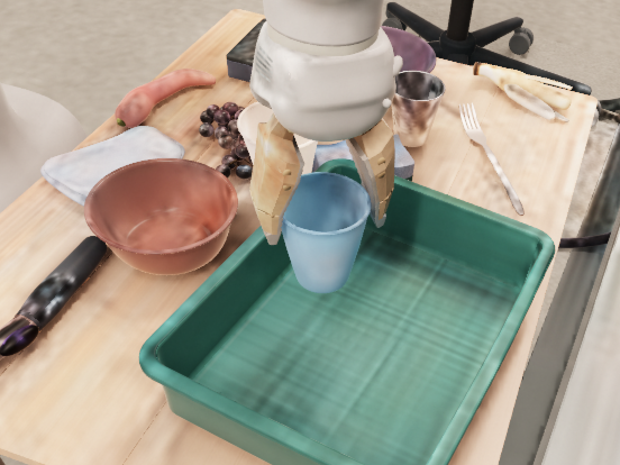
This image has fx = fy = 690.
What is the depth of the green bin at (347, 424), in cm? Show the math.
Physical size ≈ 26.2 cm
Opposite edges: (229, 256), (488, 389)
Size in the image = √((488 − 229)² + (389 − 256)²) = 291 px
Distance from the camera = focal length × physical size ÷ size in the image = 690 × 26.2 ÷ 291 = 62.1 cm
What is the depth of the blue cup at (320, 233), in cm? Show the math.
Physical size ≈ 10.0 cm
Opposite edges: (303, 286), (340, 174)
Size in the image = √((340 − 303)² + (286 − 174)²) = 118 px
Distance from the camera = focal length × physical size ÷ size in the image = 690 × 10.0 ÷ 118 = 58.5 cm
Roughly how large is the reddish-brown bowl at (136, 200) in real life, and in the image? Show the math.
Physical size ≈ 14.5 cm
Opposite edges: (84, 216), (234, 216)
Size in the image = 234 − 84 = 150 px
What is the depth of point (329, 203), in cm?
60.3
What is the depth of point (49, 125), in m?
1.145
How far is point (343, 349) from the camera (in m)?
0.669
